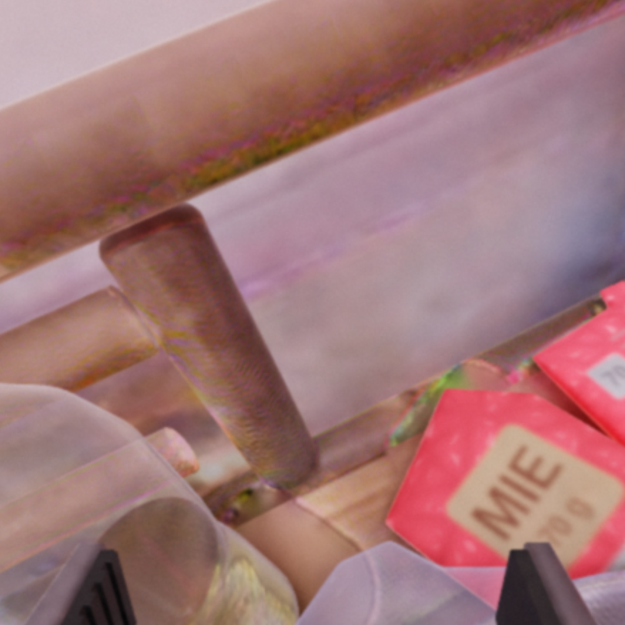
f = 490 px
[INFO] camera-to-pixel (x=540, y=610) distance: 2.9 in
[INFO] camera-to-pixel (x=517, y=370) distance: 14.4 in
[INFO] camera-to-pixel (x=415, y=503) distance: 11.0 in
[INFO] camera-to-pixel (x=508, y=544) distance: 9.5 in
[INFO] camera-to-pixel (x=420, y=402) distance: 14.3 in
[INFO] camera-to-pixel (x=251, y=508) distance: 13.6 in
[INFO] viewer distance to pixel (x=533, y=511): 9.5 in
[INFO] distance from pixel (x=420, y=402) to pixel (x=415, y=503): 3.9 in
